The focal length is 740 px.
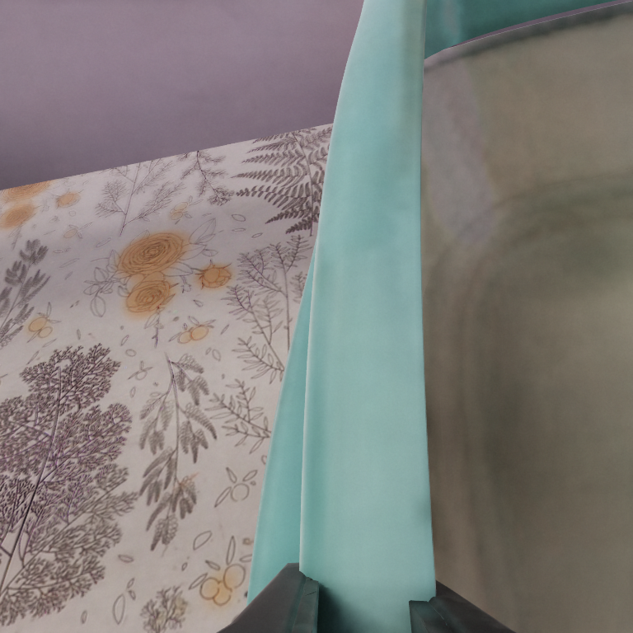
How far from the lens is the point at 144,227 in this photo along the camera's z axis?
475 mm

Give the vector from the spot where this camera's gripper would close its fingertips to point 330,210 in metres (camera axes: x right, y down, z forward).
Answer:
(-0.003, -0.056, 0.020)

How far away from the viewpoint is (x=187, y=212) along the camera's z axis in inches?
18.73

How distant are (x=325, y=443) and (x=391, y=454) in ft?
0.04

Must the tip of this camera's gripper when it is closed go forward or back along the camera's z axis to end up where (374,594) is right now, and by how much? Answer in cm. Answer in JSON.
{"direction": "back", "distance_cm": 1.7}

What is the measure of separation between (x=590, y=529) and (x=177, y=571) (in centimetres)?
15.4

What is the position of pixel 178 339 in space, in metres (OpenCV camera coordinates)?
(-0.072, 0.012, 0.386)

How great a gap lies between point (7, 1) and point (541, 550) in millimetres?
506

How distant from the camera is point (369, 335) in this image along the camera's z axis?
0.11 meters

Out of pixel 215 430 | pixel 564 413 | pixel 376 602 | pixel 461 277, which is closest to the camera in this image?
pixel 376 602

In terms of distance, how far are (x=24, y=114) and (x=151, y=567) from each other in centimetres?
42.8

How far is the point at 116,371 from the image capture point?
379mm

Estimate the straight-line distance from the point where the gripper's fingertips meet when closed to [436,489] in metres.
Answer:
0.16

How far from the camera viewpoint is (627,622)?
0.23 m

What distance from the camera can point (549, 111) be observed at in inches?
13.74

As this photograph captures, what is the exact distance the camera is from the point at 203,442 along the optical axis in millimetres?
330

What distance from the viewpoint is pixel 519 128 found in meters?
0.35

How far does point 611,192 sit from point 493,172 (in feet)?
0.20

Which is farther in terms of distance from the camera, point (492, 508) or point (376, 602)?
point (492, 508)

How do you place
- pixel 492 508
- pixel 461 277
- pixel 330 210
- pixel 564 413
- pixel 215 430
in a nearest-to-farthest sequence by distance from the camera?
pixel 330 210, pixel 492 508, pixel 564 413, pixel 215 430, pixel 461 277

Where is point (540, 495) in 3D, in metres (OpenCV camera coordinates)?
(0.081, 0.065, 0.268)

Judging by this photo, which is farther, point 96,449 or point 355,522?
point 96,449

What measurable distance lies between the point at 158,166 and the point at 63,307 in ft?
0.48

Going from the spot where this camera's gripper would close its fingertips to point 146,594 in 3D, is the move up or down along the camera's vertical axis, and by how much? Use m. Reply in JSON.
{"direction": "down", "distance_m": 0.070}

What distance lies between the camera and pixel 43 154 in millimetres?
610

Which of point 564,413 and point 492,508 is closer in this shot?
point 492,508

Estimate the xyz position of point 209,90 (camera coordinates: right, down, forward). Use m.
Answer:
(-0.082, -0.174, 0.566)
